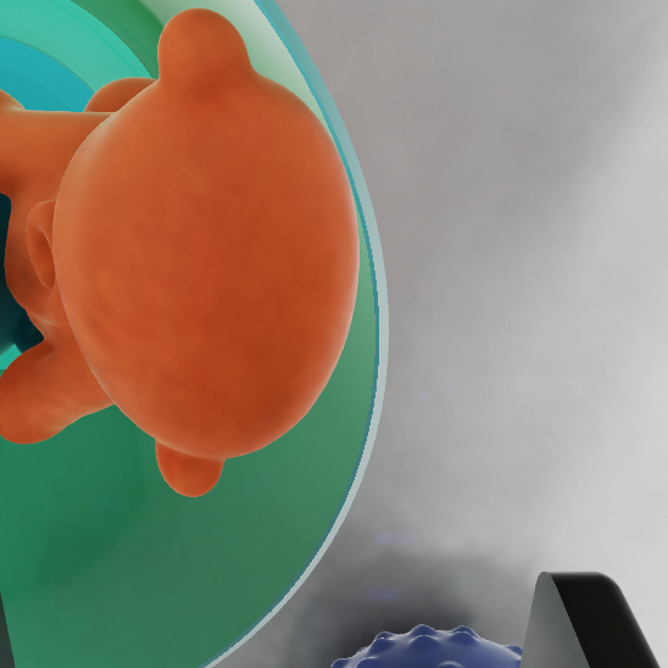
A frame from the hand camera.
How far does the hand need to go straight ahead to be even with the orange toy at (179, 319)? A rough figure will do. 2 centimeters
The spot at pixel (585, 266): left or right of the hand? right
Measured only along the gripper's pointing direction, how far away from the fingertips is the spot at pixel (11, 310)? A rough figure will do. 8 centimeters
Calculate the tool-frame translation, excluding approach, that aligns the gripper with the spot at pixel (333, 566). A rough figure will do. right by 2 centimeters, down by 10 centimeters
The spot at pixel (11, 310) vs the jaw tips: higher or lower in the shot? higher
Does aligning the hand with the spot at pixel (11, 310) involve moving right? no
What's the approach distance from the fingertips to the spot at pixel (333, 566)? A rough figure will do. 12 centimeters
